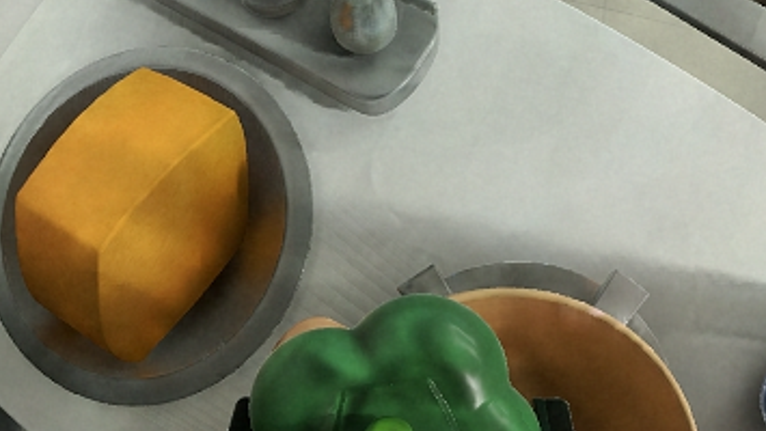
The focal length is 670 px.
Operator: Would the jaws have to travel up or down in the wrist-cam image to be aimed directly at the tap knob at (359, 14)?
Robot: It's up.
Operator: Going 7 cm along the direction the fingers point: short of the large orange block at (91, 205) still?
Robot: yes
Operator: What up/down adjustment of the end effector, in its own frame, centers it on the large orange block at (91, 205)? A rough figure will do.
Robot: Move 2 cm down.
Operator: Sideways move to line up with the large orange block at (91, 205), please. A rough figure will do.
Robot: I'd say 12 cm left.
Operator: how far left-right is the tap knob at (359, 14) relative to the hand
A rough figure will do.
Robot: That's 2 cm left.
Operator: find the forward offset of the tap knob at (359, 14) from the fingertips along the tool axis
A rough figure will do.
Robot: About 17 cm, forward only.
